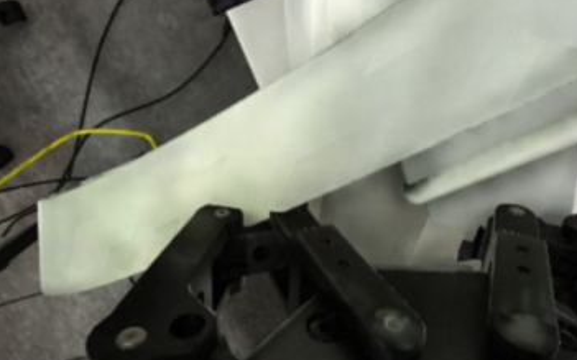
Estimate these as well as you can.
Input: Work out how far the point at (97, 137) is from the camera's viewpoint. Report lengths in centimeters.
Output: 105.5 centimeters
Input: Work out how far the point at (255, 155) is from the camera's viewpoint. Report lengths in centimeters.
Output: 11.5 centimeters
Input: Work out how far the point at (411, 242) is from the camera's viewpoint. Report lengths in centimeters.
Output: 13.1 centimeters
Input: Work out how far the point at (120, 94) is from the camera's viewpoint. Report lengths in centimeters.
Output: 101.4 centimeters
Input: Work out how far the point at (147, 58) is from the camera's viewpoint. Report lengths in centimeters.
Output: 98.1 centimeters
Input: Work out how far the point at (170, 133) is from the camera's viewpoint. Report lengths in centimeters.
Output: 104.9 centimeters
